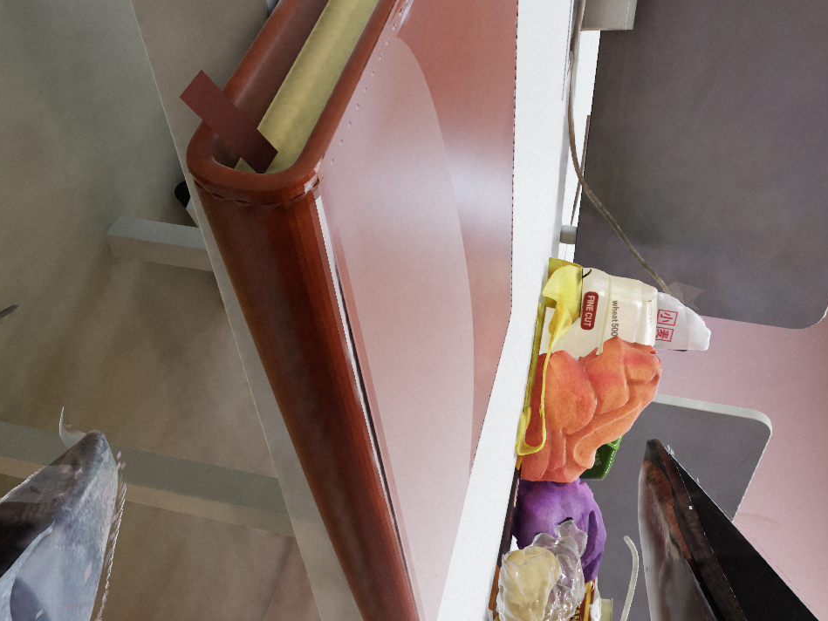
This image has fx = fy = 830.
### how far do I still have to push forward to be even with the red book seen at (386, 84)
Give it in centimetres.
About 4.3 centimetres.

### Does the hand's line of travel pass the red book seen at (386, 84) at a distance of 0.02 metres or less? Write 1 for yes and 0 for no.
0

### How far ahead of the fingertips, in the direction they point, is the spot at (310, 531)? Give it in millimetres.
About 87 millimetres.

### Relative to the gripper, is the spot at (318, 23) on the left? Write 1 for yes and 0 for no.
1

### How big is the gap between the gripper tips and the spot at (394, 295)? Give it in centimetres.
About 4.6 centimetres.

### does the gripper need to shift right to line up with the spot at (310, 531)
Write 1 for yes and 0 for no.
0

